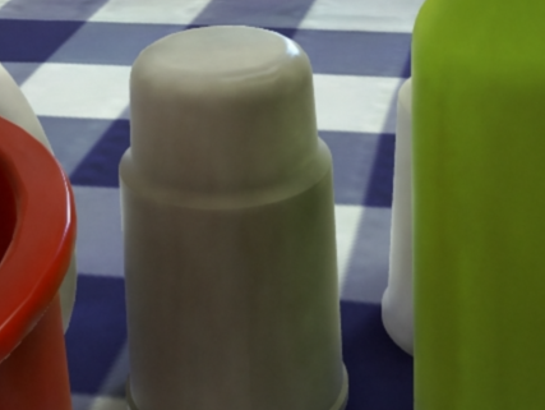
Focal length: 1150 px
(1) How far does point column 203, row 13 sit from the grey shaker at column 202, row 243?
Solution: 25.5 cm
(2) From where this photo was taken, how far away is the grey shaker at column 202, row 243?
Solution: 18.8 cm
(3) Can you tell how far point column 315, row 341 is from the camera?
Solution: 20.3 cm
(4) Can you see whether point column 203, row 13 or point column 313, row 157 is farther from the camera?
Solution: Point column 203, row 13
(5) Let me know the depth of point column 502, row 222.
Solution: 15.8 cm
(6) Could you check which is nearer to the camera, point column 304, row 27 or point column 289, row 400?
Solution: Point column 289, row 400
